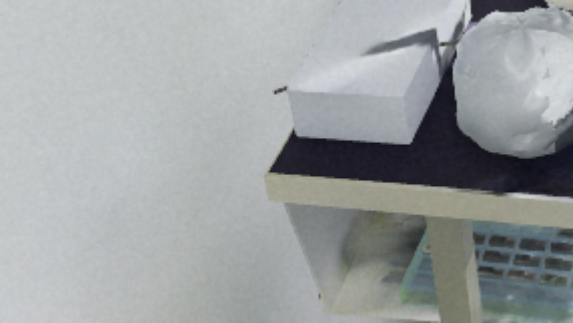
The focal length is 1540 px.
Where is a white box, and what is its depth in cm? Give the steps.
Location: (393, 89)
Edges: (324, 26), (440, 81)
Size in pixels = √((440 − 324)² + (81 − 26)²) = 128 px
True size ≈ 14.2 cm
Depth = focal length × true size / size in pixels = 1540 × 14.2 / 128 = 170.8 cm
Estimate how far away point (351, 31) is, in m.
1.70
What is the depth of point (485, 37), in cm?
159.8
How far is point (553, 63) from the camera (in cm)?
153.3
